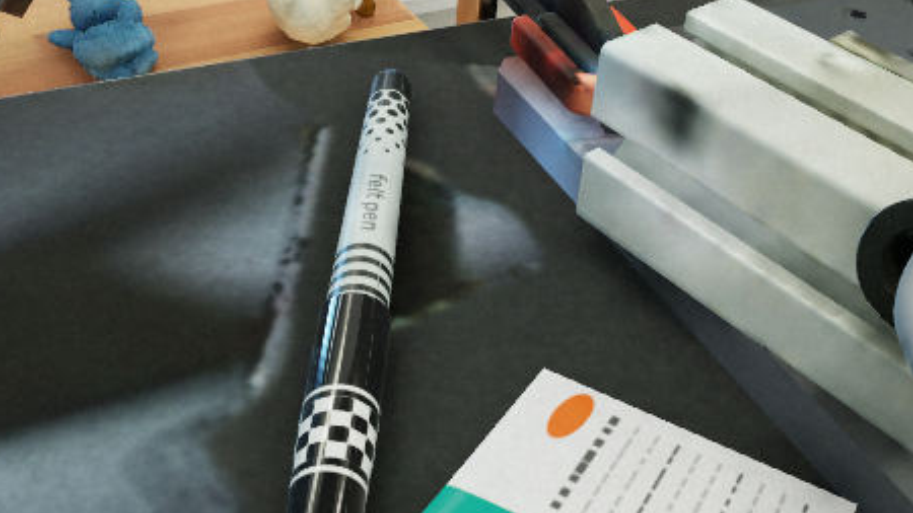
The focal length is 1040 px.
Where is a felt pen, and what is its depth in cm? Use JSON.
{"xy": [335, 459], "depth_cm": 15.5}
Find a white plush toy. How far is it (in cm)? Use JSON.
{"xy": [319, 17], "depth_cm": 56.2}
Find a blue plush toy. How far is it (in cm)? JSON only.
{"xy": [102, 29], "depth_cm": 52.6}
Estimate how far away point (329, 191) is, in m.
0.229
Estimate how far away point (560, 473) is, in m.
0.169
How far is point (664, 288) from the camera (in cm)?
21.0
